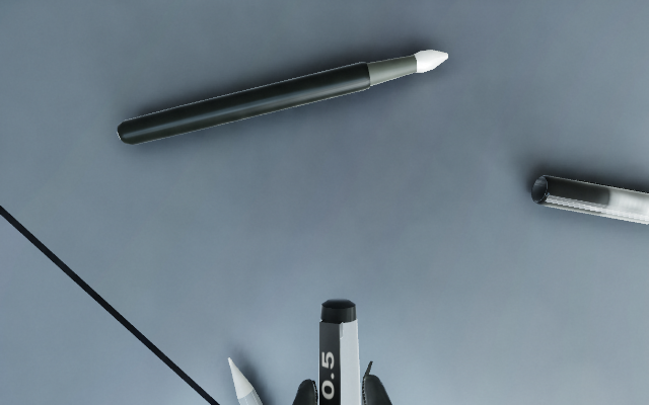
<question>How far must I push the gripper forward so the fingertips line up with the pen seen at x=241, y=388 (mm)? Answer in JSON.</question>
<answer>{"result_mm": 27}</answer>
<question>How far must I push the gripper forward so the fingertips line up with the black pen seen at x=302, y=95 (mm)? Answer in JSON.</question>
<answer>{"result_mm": 74}</answer>
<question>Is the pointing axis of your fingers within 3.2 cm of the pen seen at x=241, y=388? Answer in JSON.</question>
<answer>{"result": false}</answer>
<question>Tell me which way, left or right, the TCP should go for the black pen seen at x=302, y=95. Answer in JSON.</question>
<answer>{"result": "left"}</answer>
